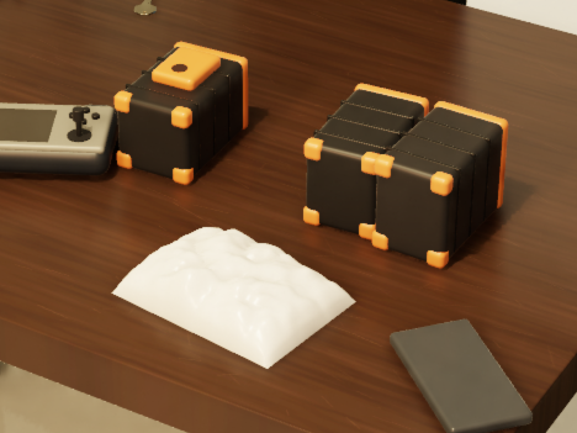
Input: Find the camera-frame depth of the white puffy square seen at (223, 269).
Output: 180cm
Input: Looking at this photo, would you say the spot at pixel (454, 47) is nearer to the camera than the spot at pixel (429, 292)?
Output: No
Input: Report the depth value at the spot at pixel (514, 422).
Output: 167cm
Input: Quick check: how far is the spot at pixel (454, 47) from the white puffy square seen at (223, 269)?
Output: 53cm
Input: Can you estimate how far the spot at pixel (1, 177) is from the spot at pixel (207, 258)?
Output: 28cm
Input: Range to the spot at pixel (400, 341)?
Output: 176cm
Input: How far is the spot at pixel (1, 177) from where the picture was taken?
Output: 199cm
